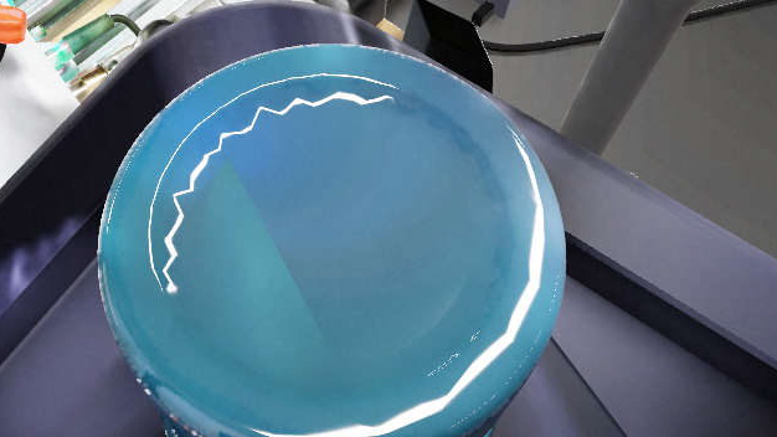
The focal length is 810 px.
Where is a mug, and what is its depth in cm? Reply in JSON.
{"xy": [294, 345], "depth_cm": 15.5}
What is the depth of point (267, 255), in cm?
16.3
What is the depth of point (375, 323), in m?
0.157
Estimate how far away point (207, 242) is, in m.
0.164
